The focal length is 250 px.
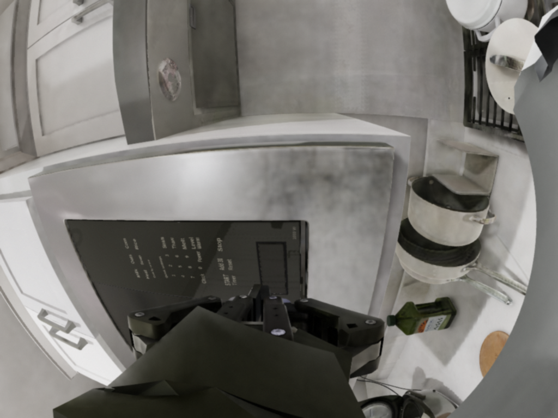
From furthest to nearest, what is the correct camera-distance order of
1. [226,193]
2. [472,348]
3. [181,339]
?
[472,348], [226,193], [181,339]

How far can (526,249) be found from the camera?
0.415 metres

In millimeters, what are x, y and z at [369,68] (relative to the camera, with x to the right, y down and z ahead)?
(278, -433, 655)

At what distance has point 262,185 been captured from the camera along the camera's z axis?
21.6 cm

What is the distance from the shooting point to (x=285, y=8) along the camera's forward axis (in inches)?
23.52

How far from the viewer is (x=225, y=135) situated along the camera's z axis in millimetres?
251

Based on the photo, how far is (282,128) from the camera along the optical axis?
0.928ft

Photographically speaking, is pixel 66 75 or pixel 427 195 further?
pixel 427 195

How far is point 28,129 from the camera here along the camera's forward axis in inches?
19.74

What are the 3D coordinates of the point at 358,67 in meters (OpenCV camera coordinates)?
(0.245, -0.433, 0.658)

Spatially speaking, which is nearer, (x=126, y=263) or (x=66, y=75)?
(x=126, y=263)

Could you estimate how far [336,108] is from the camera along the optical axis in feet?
2.357

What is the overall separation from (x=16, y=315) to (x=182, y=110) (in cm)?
88.0

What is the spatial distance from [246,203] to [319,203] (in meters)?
0.065

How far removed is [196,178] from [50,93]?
0.703 metres

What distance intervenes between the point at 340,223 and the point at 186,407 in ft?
0.692

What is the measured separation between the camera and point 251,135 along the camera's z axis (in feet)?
0.762

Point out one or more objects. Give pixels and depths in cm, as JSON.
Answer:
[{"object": "green oil bottle", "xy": [413, 324], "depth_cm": 73.6}, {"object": "gas stove", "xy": [510, 135], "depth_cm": 42.4}, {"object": "pan rack", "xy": [476, 163], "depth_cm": 63.9}, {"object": "cream pan", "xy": [455, 227], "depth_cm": 55.0}]
